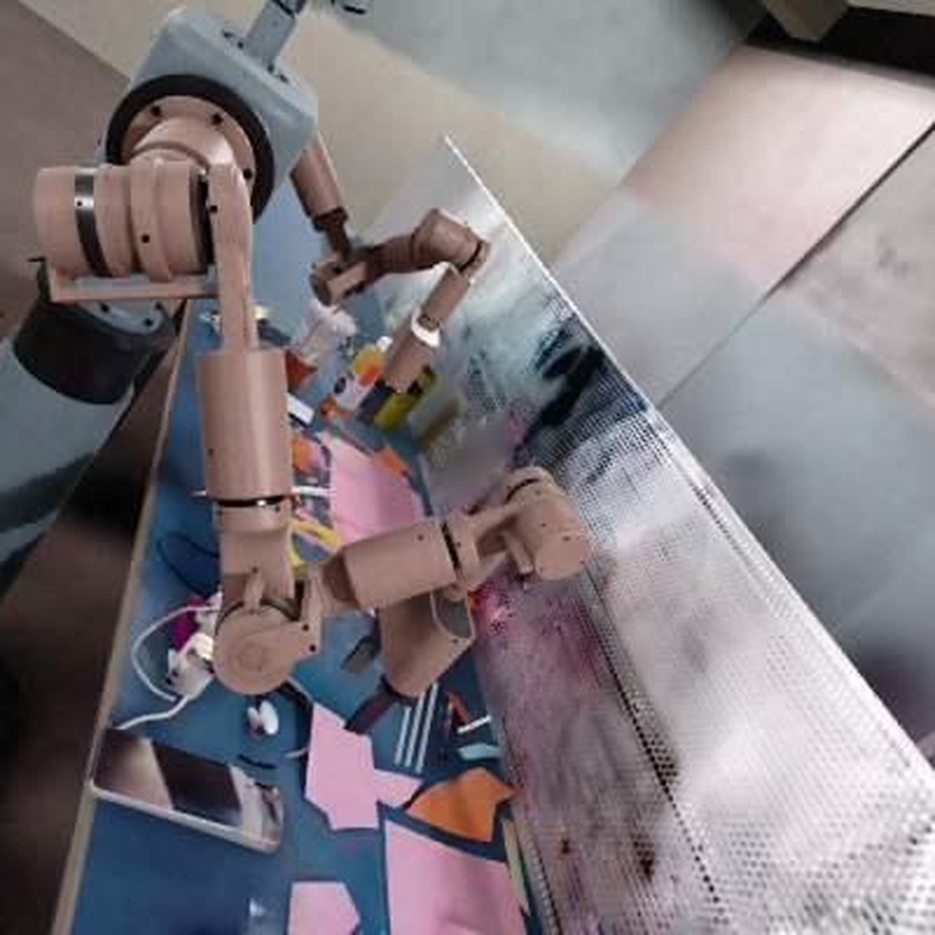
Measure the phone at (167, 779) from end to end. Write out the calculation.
True size ≈ 15.8 cm
Edges: (93, 758), (243, 802)
Apparent size = √((243 - 93)² + (802 - 758)²) = 156 px
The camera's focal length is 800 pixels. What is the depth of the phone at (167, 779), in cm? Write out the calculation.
Depth = focal length × true size / apparent size = 800 × 15.8 / 156 = 81.0 cm
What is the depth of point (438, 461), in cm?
180.1
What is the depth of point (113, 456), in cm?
238.4
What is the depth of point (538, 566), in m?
0.735
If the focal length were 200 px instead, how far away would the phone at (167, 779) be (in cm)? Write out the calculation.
Depth = focal length × true size / apparent size = 200 × 15.8 / 156 = 20.3 cm
